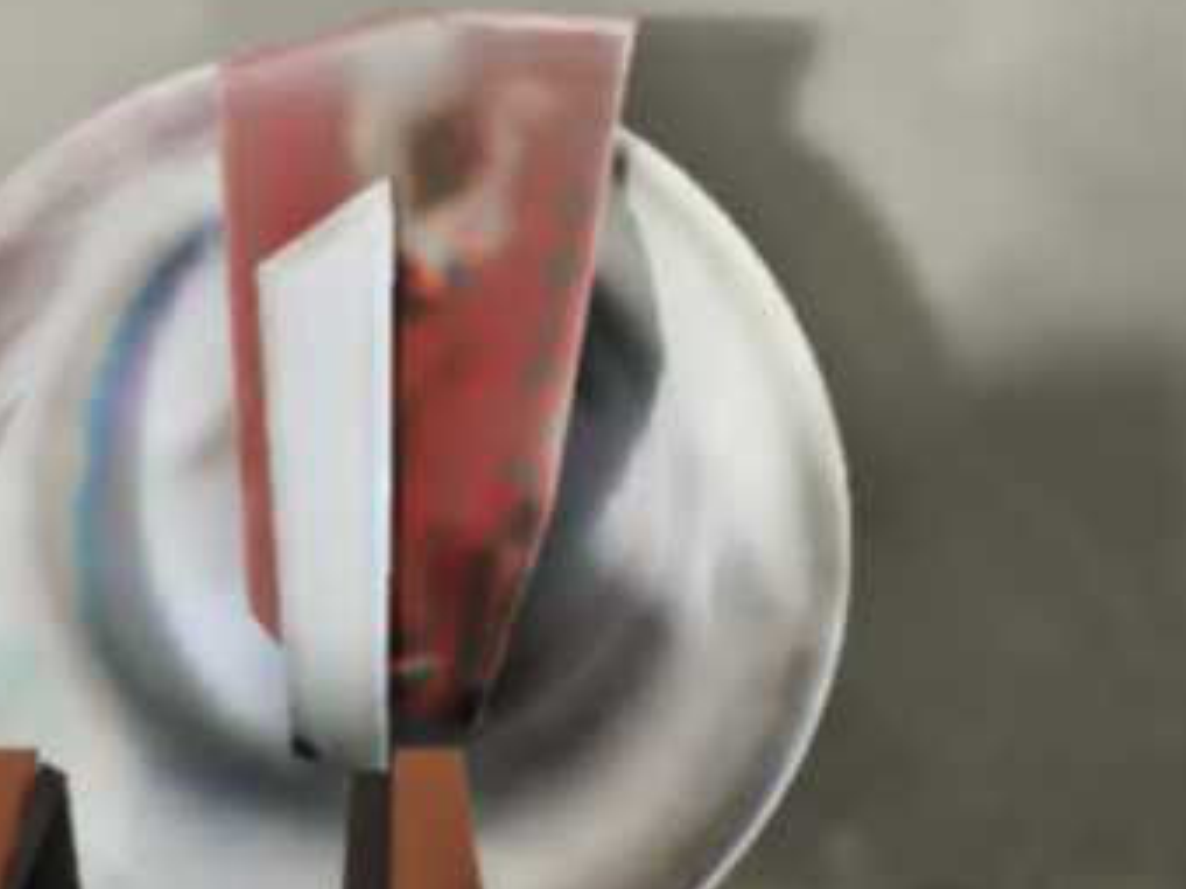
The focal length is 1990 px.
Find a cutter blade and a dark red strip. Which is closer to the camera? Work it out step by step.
Cutter blade: pixel (309, 453), depth ≈ 18.4 cm
Dark red strip: pixel (453, 92), depth ≈ 16.2 cm
Depths: 16.2 < 18.4
Closer to the camera: dark red strip
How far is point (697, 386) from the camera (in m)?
0.20
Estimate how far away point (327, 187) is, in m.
0.17
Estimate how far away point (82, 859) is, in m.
0.18
